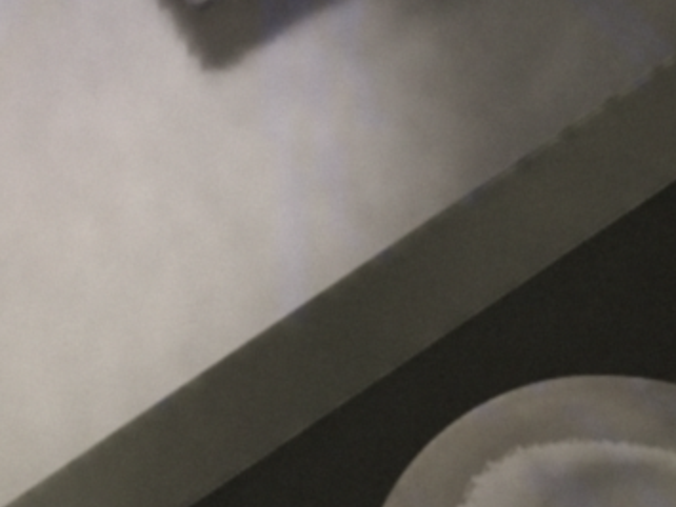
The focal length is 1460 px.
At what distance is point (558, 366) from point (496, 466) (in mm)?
213

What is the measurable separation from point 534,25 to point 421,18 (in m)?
0.026

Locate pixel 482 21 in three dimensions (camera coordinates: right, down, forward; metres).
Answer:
(0.033, -0.053, 0.338)

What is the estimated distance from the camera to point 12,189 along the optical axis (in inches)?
13.29

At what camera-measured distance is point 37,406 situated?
1.094ft

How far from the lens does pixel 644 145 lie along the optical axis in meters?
0.248

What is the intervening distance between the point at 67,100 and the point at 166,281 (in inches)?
1.90

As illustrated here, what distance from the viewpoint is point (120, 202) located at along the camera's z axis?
33.7 centimetres

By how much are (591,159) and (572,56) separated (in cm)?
9.3

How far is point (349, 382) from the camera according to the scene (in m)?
0.248

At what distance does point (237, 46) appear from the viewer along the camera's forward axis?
33.9cm

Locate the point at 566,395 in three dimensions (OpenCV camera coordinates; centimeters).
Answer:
(2.9, 1.8, 18.5)

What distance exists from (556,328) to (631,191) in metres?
0.132

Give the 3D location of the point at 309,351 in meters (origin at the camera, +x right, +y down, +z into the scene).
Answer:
(-0.005, 0.017, 0.249)

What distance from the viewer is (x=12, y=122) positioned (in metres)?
0.339

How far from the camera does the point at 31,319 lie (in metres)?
0.335

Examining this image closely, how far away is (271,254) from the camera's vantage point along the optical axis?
1.099 feet
